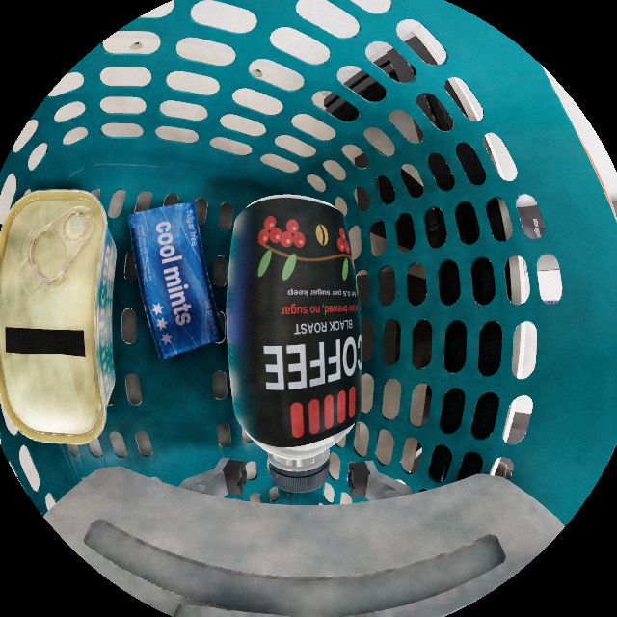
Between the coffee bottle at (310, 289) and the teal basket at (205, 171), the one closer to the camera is the coffee bottle.
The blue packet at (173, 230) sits ten centimetres from the camera.
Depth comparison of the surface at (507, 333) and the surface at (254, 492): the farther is the surface at (254, 492).
